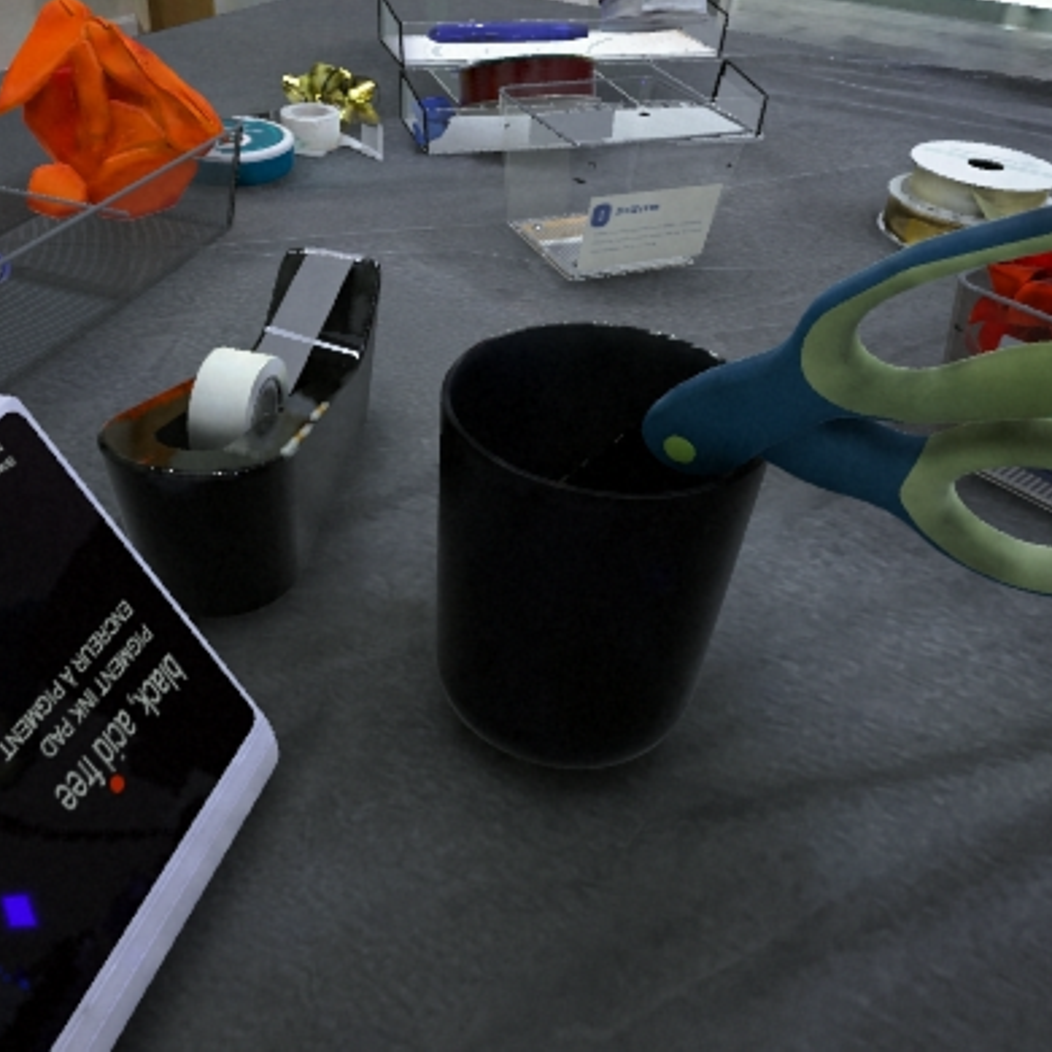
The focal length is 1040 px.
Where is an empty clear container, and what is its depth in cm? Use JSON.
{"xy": [594, 206], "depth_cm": 51.6}
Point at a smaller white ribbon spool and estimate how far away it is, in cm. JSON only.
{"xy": [988, 195], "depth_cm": 57.5}
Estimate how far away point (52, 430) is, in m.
0.425
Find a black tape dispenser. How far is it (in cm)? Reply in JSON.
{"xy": [179, 497], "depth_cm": 29.9}
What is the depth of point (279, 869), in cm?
26.9
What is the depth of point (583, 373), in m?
0.298
